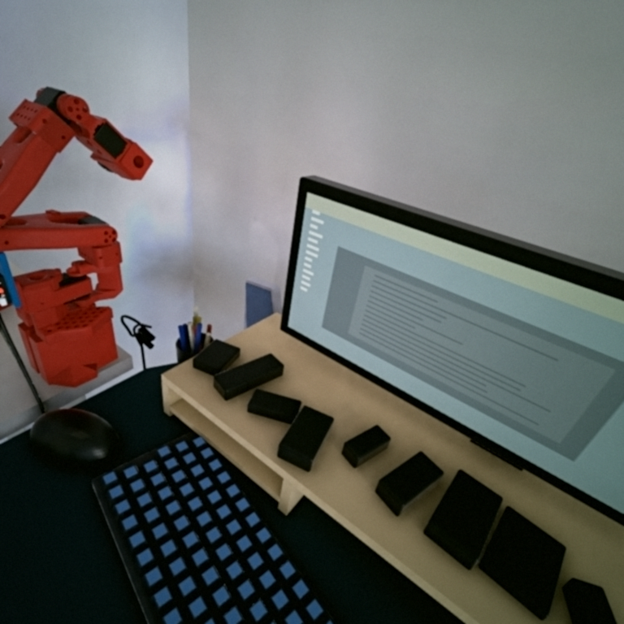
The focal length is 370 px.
<question>How far back from the lens is pixel [68, 597]?</question>
<answer>12.4 inches</answer>
<question>Tell me how far into the scene the mouse @ [67, 432] sits, measured from the camera.</question>
<answer>16.1 inches</answer>
<question>How far is pixel [67, 366] from where the picture was taken?</question>
<answer>19.2 inches</answer>
<question>The keyboard @ [216, 561] vs pixel [183, 214]: is the first one nearer the camera? True or false?</question>
<answer>True</answer>
<question>Say the depth of pixel [569, 314].</question>
<answer>12.1 inches</answer>
<question>Tell me how far into the scene pixel [467, 359] sits, measured from the camera.</question>
<answer>14.7 inches</answer>
